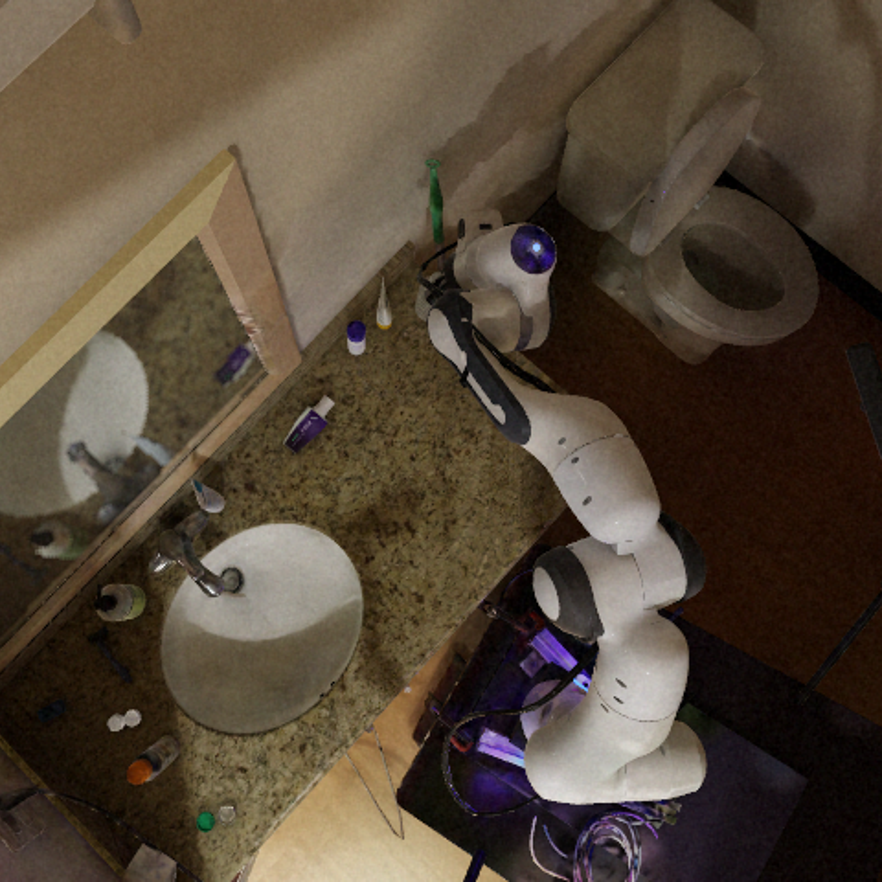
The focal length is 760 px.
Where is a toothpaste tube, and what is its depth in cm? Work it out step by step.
Position in the image: (305, 430)
Endpoints: (290, 448), (319, 413)
Size in the image = sqrt((319 - 290)^2 + (448 - 413)^2) = 45 px
True size: about 8.9 cm
Depth = focal length * true size / size in the image = 760 * 8.9 / 45 = 150.3 cm
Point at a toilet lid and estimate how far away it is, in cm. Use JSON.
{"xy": [724, 135], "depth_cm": 167.1}
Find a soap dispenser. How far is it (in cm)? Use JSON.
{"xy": [135, 599], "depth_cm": 137.8}
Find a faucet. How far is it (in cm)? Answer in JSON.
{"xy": [160, 566], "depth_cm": 145.3}
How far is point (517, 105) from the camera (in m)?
1.412
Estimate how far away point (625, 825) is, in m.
1.458
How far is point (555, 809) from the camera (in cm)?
146.7
